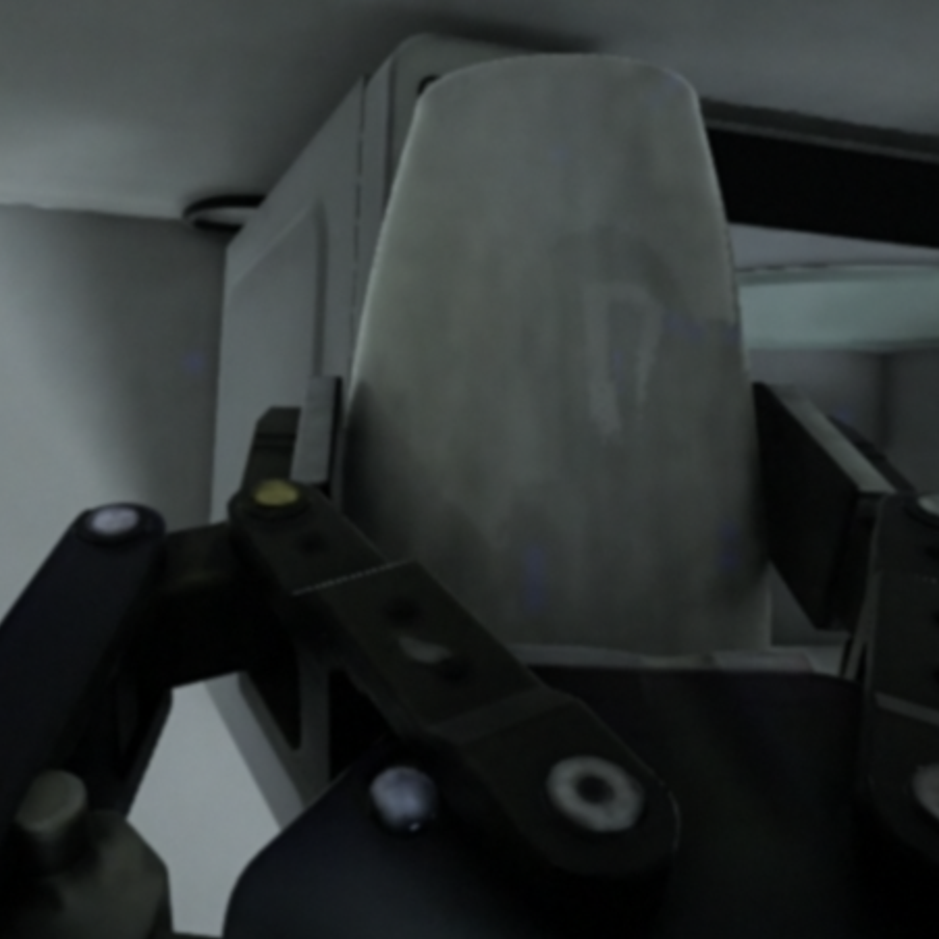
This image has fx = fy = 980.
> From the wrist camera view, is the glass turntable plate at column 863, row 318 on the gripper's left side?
no
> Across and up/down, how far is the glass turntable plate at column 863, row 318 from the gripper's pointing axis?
It's 19.4 cm right and 8.0 cm down.
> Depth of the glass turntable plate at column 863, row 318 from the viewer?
Maybe 44.8 cm.
